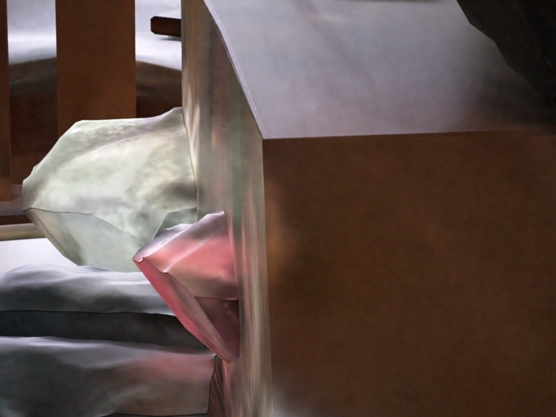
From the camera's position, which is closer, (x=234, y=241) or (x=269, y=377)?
(x=269, y=377)

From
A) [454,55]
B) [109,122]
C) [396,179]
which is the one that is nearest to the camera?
[396,179]

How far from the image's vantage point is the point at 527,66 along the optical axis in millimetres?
441

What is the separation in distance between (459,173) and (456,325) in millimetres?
35

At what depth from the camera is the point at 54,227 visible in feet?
2.136

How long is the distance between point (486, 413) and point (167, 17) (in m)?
0.849

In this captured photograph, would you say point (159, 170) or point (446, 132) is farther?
point (159, 170)

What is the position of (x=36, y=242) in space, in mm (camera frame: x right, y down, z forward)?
(-94, 13, 767)

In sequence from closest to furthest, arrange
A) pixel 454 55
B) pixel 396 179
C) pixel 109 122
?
pixel 396 179, pixel 454 55, pixel 109 122

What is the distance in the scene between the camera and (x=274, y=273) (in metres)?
0.424

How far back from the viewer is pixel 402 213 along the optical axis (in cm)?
42.4

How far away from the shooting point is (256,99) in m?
0.453

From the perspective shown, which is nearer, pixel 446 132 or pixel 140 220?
pixel 446 132

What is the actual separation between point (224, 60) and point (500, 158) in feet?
0.410

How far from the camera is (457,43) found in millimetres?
518

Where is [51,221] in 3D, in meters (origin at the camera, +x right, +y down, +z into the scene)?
(-0.075, 0.004, 0.650)

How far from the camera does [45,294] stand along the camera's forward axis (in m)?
0.579

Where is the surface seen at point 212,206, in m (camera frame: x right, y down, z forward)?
(-0.020, -0.001, 0.586)

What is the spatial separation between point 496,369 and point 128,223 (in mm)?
220

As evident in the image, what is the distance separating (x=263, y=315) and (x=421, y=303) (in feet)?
0.120

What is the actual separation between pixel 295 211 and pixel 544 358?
0.219 ft

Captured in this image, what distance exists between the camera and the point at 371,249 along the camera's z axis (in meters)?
0.425

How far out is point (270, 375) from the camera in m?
0.432
